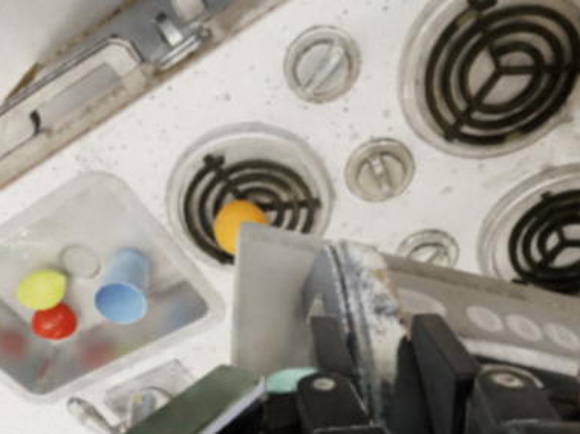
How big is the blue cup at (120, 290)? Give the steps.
Real span ~ 7.4 cm
Opposite edges: (118, 322), (123, 247)
Span in pixels = sqrt((123 - 118)**2 + (322 - 247)**2) = 75 px
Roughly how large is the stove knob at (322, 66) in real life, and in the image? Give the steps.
Real span ~ 3.5 cm
Opposite edges: (322, 39), (322, 93)
Span in pixels = 93 - 39 = 54 px
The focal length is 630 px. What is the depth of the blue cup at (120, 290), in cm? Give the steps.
Distance from the camera = focal length * real span / span in pixels = 630 * 7.4 / 75 = 62.2 cm
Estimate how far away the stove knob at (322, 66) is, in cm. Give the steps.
Distance from the camera = focal length * real span / span in pixels = 630 * 3.5 / 54 = 40.8 cm
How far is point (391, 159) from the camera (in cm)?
47.3
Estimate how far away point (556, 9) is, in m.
0.410
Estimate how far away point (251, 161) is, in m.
0.474
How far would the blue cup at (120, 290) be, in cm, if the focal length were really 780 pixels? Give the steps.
Distance from the camera = focal length * real span / span in pixels = 780 * 7.4 / 75 = 77.0 cm
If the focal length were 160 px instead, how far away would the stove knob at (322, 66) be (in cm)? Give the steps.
Distance from the camera = focal length * real span / span in pixels = 160 * 3.5 / 54 = 10.4 cm
